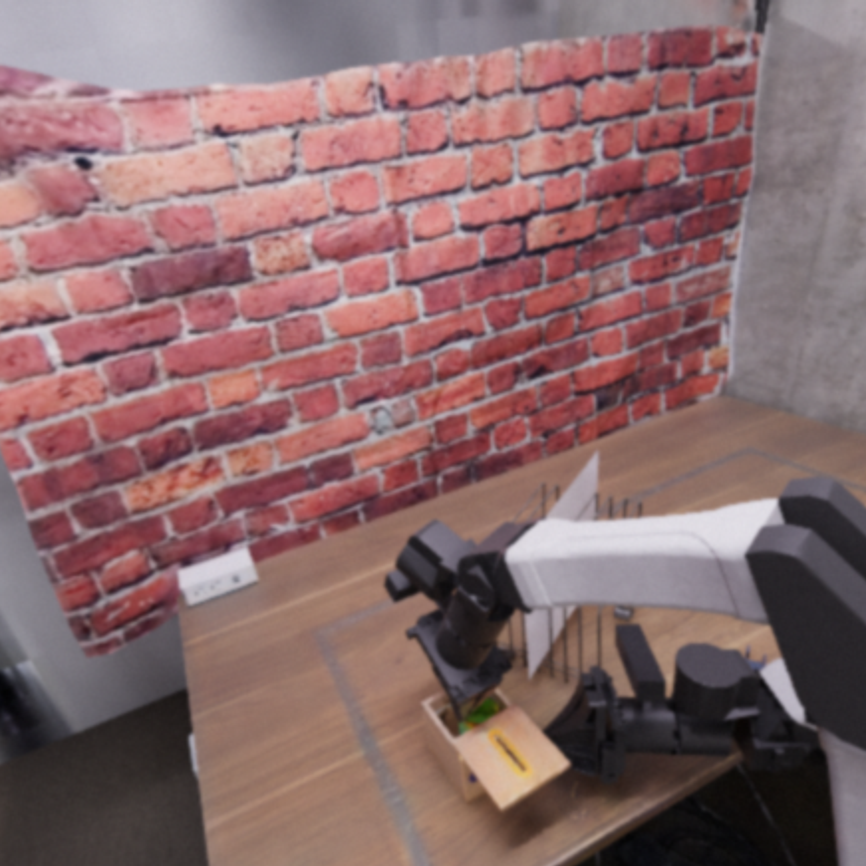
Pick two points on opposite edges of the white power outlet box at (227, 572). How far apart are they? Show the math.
Physical size ≈ 13.8 cm
Edges: (181, 589), (253, 564)
Size in pixels = sqrt((253 - 181)^2 + (589 - 564)^2) = 76 px
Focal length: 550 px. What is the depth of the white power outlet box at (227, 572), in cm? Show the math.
Depth = focal length * physical size / size in pixels = 550 * 13.8 / 76 = 99.9 cm
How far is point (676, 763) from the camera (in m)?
0.638
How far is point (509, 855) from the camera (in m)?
0.580
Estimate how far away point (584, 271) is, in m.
1.197
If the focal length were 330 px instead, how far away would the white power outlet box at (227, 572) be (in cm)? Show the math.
Depth = focal length * physical size / size in pixels = 330 * 13.8 / 76 = 59.9 cm
